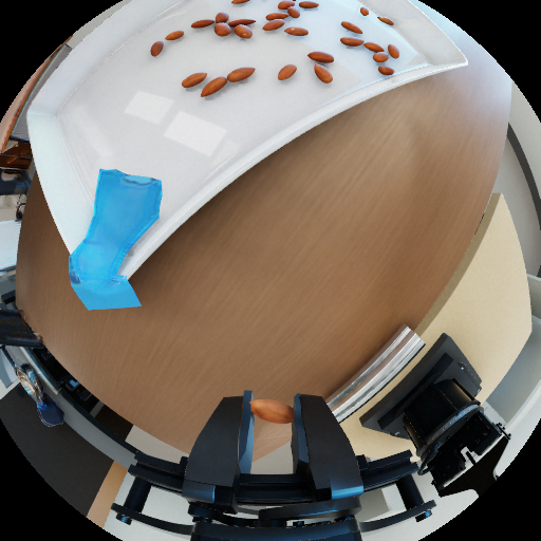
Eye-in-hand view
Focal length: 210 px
Q1. Find the distance between the silver aluminium bar seen at (x=408, y=348) and the brown almond seen at (x=209, y=91). Measure in centimeters.
A1. 24.6 cm

Q2. From the camera, how far is the brown almond seen at (x=209, y=91), in centimeters?
A2. 10.6 cm

Q3. Depth to the silver aluminium bar seen at (x=408, y=348), please. Measure in centimeters.
A3. 14.1 cm

Q4. From where this photo was taken, how far away is the spot at (x=499, y=209), in centimeters?
A4. 16.5 cm

